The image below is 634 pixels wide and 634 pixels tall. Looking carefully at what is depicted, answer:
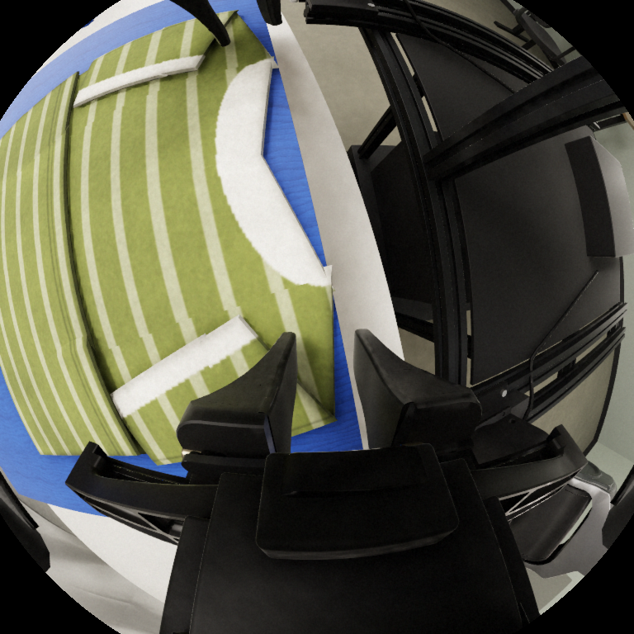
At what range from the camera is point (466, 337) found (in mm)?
262

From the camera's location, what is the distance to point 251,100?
10.7 centimetres

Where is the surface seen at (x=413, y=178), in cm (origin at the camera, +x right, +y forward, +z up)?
(11.0, 24.9, 15.7)

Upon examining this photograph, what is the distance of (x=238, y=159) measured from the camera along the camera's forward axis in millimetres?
113

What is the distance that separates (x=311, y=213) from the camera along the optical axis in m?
0.13

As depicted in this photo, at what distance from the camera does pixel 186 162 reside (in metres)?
0.11

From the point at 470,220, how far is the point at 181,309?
285mm

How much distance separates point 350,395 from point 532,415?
362 mm

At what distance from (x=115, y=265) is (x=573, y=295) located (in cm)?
59.0

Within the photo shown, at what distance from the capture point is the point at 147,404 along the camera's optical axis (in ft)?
0.40

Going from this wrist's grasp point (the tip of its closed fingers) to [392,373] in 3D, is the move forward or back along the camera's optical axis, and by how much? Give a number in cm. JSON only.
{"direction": "back", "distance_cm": 4.7}

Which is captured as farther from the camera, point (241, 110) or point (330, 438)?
point (330, 438)

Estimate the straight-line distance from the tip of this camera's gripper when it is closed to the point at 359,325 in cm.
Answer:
10.7

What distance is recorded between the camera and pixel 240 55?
9.9 centimetres

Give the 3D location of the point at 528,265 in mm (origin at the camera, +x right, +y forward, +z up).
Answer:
(285, 259, 70)

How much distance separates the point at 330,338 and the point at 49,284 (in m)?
0.18

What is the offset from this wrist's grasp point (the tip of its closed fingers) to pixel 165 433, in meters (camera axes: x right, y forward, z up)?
(-0.096, 0.002, -0.055)

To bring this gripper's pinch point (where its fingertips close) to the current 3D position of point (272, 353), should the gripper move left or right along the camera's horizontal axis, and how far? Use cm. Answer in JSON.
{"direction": "left", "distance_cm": 2.1}

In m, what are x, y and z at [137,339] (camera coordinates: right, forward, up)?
(-0.100, 0.119, -0.013)

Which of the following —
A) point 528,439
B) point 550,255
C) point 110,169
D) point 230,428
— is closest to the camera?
point 230,428

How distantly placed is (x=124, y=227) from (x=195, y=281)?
5.6cm

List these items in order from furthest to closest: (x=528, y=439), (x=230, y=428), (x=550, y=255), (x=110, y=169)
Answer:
(x=550, y=255), (x=528, y=439), (x=110, y=169), (x=230, y=428)

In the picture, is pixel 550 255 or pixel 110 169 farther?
pixel 550 255

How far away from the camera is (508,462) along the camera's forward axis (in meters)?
0.06

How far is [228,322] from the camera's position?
0.12m

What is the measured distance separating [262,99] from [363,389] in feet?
0.53
